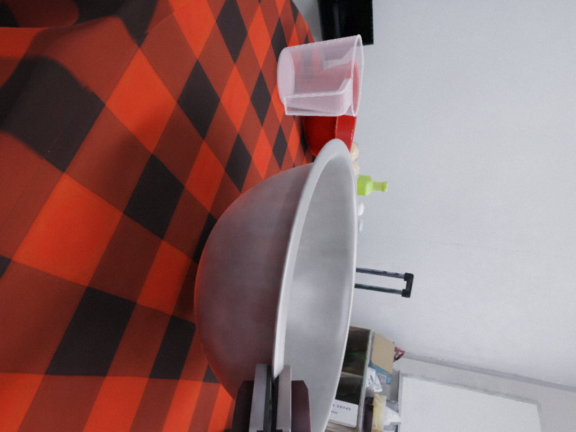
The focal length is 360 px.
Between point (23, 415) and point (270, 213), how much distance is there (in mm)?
134

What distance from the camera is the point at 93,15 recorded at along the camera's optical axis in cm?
18.5

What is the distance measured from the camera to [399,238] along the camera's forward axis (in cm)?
191.7

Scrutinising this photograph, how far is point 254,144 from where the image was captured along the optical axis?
353mm

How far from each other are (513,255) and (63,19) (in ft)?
6.69

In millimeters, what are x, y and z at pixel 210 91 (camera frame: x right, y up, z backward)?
(-57, 92, -265)

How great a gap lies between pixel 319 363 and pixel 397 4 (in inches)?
49.42

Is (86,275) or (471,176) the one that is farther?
(471,176)

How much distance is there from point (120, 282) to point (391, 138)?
4.842 feet

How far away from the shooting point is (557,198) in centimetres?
150.3

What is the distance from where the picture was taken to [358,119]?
1.50 meters

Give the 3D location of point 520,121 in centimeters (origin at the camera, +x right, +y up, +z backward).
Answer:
(86.5, 35.1, -133.0)

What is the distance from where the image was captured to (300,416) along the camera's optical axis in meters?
0.13

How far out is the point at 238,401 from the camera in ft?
0.44

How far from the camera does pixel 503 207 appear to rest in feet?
5.27

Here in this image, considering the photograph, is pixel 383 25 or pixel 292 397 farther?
pixel 383 25

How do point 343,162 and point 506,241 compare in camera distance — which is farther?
point 506,241

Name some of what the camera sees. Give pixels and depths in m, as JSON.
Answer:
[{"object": "clear measuring jug", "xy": [332, 70], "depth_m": 0.363}, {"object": "large grey bowl", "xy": [293, 224], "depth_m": 0.150}]
